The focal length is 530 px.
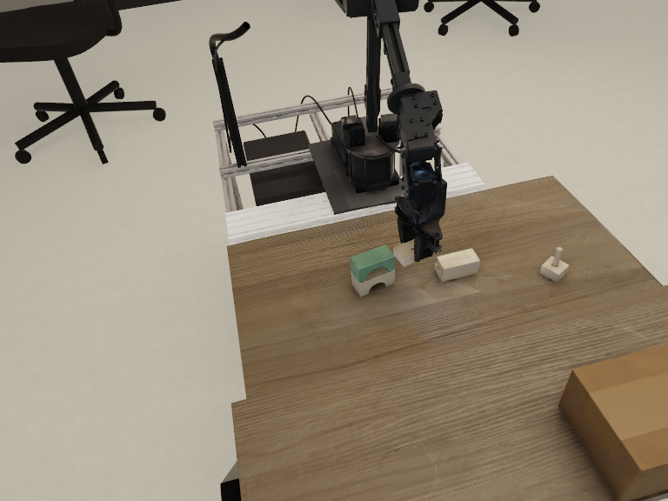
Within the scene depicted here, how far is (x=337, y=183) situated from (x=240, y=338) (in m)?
0.408

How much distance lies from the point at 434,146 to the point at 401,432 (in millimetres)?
321

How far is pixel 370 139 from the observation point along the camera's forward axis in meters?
0.994

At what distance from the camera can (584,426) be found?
1.574 ft

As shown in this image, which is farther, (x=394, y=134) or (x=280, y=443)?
(x=394, y=134)

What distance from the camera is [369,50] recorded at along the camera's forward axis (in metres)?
0.841

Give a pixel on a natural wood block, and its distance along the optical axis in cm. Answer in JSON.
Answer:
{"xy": [547, 268], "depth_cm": 81.1}

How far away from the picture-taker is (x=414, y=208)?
65.7 centimetres

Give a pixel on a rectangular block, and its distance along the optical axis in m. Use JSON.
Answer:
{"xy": [448, 263], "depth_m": 0.817}

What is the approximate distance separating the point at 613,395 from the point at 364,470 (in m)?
0.230

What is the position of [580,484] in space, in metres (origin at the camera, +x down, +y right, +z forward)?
(0.206, 0.218, 0.468)

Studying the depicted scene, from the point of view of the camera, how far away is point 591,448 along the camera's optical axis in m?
0.476

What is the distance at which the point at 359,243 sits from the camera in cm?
91.2

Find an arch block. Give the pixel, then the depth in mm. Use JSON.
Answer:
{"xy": [362, 287], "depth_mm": 810}

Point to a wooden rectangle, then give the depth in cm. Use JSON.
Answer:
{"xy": [408, 257], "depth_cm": 73.1}

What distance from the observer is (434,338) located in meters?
0.754

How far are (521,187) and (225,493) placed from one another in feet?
2.463

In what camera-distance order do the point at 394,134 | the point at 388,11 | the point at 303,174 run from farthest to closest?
the point at 303,174, the point at 394,134, the point at 388,11

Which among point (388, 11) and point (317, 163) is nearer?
point (388, 11)

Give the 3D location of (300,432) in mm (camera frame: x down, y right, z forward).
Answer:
(181, -33, 525)

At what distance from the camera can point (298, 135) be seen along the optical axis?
1.319m
